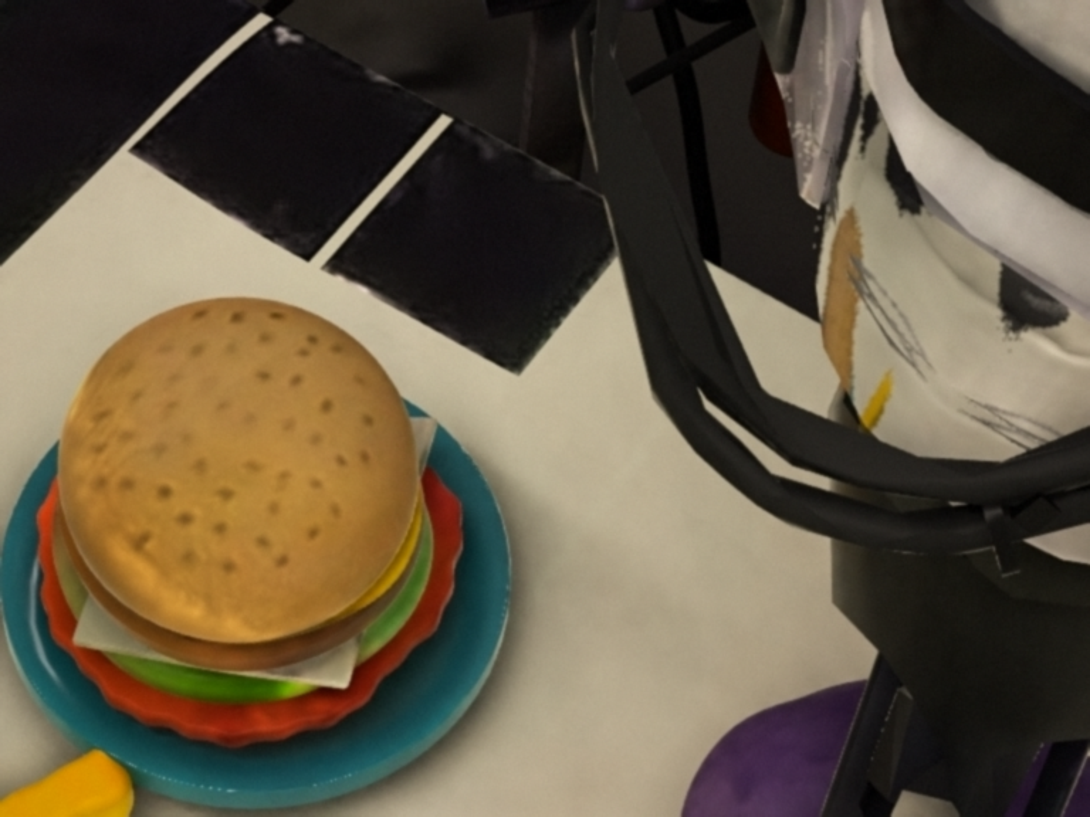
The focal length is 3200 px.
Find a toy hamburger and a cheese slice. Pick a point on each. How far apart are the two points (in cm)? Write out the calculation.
Toy hamburger: at (183, 505), depth ≈ 56.4 cm
Cheese slice: at (398, 562), depth ≈ 58.0 cm
Gap across the image ≈ 3.9 cm
Depth gap = 58.0 - 56.4 = 1.6 cm
Straight-line distance = √(gap across the image² + depth gap²) = √(3.9² + 1.6²) = 4.2 cm
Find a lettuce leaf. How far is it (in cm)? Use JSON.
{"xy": [219, 684], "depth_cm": 59.0}
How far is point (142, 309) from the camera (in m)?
0.671
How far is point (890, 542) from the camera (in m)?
0.360
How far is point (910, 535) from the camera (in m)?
0.359
